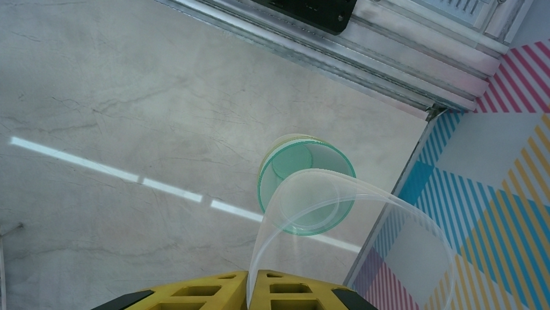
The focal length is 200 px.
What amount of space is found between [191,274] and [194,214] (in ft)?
0.343

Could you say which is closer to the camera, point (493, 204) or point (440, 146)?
point (493, 204)

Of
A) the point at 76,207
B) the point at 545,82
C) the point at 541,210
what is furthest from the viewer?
the point at 76,207

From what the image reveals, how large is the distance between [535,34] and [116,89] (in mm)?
526

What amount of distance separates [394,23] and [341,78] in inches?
3.46

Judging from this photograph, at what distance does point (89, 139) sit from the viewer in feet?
0.893

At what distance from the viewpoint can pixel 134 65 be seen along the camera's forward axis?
0.255 m

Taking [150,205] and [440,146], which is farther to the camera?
[440,146]

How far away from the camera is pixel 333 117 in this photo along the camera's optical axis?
0.278 metres

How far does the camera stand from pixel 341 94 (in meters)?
0.272

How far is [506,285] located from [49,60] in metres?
0.562

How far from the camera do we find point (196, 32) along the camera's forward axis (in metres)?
0.250

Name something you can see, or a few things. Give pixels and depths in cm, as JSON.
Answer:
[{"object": "pale green cup", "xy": [282, 141], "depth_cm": 16.8}]

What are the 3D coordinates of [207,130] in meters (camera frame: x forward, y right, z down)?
(0.275, -0.093, -0.033)

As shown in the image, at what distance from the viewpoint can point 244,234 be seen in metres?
0.309

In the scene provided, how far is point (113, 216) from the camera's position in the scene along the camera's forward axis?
11.63 inches

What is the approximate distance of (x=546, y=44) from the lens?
23.1 centimetres

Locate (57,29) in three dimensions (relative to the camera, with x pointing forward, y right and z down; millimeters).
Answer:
(244, -263, -152)
